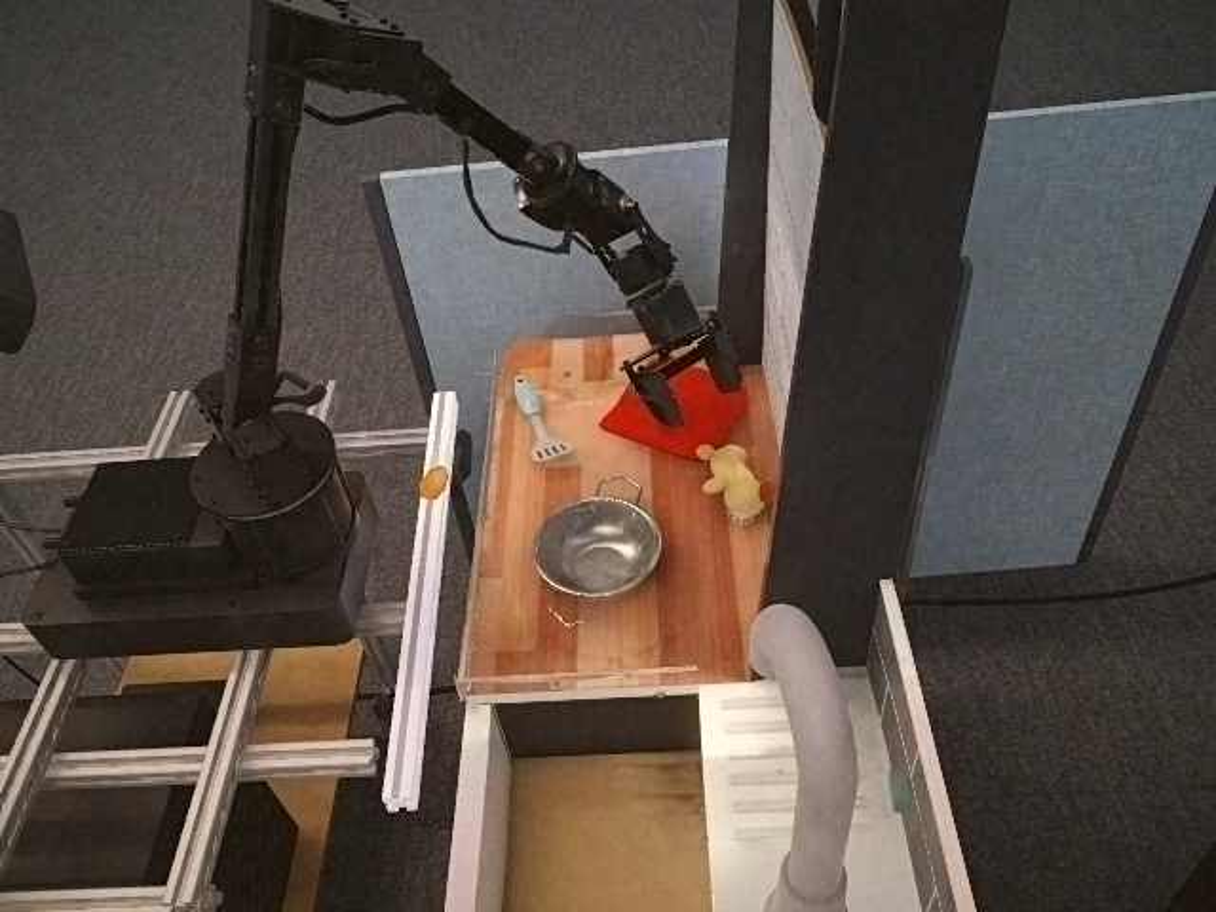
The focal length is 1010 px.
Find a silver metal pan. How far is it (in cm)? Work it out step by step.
Pixel: (591, 553)
Edges: (549, 581), (651, 514)
Apparent span = sqrt((651 - 549)^2 + (581 - 514)^2) = 122 px
True span: about 9.5 cm
Distance = focal length * true span / apparent span = 1010 * 9.5 / 122 = 78.6 cm
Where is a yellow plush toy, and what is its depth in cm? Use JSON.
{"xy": [740, 498], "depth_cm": 77.7}
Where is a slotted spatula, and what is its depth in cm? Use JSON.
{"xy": [544, 439], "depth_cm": 87.0}
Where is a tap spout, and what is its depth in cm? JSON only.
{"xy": [814, 871], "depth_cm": 49.2}
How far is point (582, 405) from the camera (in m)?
0.900
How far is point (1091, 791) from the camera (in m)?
1.146
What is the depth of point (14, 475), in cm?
95.2
